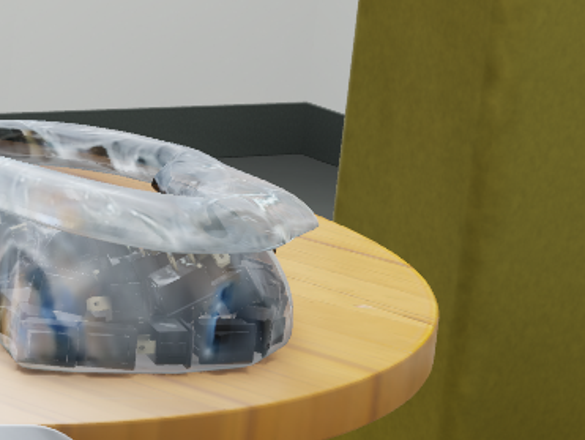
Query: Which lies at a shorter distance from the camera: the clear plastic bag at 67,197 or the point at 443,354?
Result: It's the clear plastic bag at 67,197.
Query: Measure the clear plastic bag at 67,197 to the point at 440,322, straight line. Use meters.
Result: 0.66 m
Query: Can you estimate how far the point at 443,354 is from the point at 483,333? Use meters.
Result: Close to 0.03 m.
